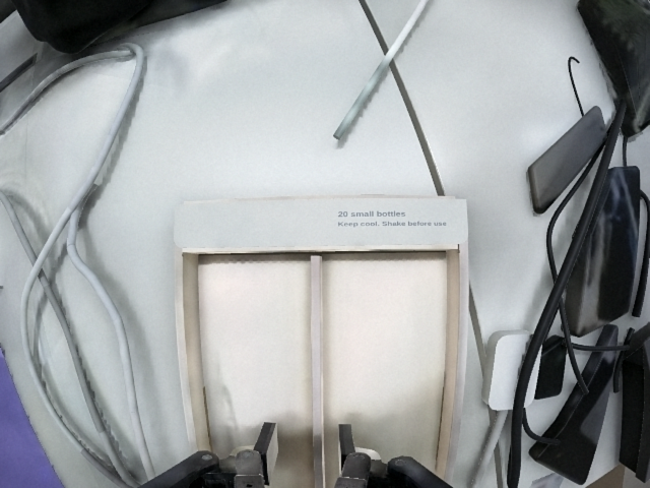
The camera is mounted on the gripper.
end effector approach distance the black plug: 13 mm.
side shift to align with the black plug: 174 mm to the right.
planar TCP move to the dark grey hub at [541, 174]: 168 mm to the right, then 166 mm up.
gripper-frame up/down to the black tapered block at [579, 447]: 54 mm down.
pixel [329, 285] vertical alignment error from the gripper axis, hand camera: 90 mm up.
tip-to-pixel [168, 83] offset: 117 mm to the left, then 247 mm up, then 39 mm forward.
sideways move to the black tapered block: 221 mm to the right.
